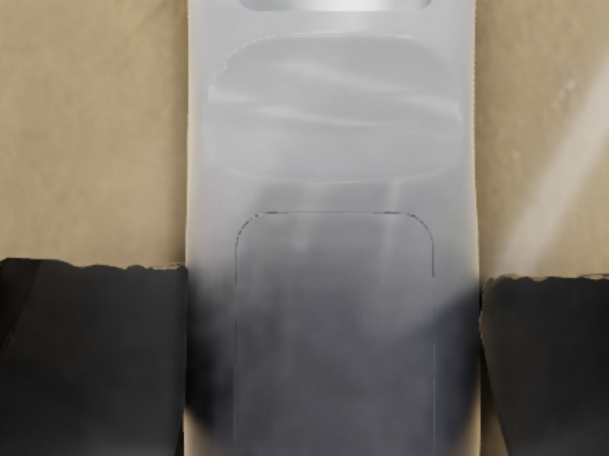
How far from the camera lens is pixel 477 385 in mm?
103

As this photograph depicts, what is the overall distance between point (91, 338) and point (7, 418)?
0.053 ft

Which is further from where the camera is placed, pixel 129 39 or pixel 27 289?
pixel 129 39

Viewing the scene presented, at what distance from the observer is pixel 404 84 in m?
0.100

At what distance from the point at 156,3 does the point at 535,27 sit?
0.064 metres

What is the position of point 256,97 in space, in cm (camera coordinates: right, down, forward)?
(-0.7, -1.9, 10.0)

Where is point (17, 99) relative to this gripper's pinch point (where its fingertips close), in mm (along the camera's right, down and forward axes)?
(-52, -27, 9)

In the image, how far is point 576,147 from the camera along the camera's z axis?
117mm

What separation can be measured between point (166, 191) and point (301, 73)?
33 millimetres

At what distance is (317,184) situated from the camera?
0.095 meters

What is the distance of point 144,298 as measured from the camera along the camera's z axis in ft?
0.258

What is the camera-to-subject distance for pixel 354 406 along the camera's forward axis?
0.310 ft

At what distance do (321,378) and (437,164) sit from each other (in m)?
0.034

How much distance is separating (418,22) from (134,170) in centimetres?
5.2

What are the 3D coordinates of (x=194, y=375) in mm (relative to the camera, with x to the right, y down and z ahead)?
(-16, 21, 101)

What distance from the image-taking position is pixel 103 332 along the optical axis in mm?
64

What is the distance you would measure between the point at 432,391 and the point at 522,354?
0.013 metres

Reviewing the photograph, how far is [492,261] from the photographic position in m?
0.117

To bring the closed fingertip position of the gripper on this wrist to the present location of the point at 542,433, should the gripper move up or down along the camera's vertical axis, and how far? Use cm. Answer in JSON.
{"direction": "down", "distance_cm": 2.0}

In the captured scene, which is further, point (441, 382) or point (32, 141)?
point (32, 141)

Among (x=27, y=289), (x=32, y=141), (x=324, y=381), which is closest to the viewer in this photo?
(x=27, y=289)

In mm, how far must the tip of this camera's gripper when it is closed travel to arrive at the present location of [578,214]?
43

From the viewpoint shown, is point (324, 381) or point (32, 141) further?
point (32, 141)

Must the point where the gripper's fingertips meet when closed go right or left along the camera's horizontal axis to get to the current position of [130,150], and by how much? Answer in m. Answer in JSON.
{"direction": "left", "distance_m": 0.033}

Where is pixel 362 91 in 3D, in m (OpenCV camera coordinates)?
(0.008, -0.019, 0.100)

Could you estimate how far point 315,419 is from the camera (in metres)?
0.095

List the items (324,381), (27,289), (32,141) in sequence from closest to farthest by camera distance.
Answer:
(27,289)
(324,381)
(32,141)
